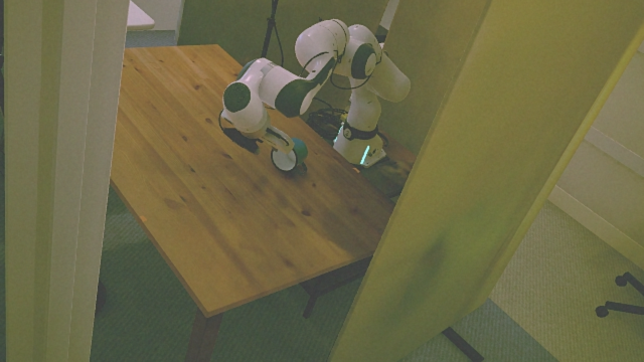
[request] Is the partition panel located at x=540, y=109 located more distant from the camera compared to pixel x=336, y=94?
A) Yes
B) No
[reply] B) No
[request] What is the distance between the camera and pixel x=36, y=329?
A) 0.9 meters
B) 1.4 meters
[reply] A) 0.9 meters
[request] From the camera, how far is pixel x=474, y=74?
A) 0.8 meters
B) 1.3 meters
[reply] B) 1.3 meters
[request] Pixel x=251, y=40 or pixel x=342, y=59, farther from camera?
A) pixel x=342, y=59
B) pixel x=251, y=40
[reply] B) pixel x=251, y=40
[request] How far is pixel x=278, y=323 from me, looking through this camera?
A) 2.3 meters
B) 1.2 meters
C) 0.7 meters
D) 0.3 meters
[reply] A) 2.3 meters
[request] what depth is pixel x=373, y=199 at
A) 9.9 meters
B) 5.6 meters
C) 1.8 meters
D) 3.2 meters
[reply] C) 1.8 meters
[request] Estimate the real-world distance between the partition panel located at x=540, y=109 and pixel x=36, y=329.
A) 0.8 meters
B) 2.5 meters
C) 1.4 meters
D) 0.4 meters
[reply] C) 1.4 meters
